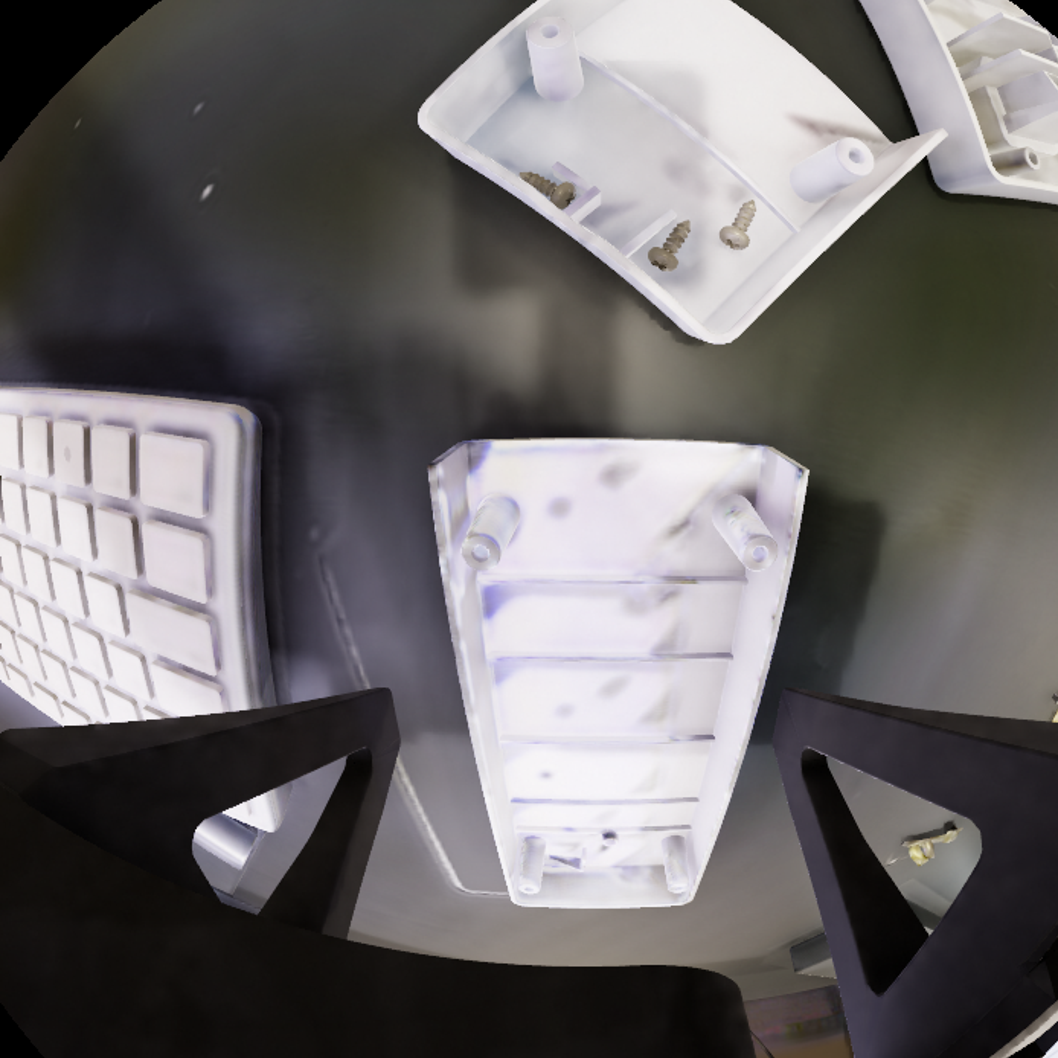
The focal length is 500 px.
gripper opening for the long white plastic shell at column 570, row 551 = 2.4 in
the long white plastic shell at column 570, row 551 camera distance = 3.8 in
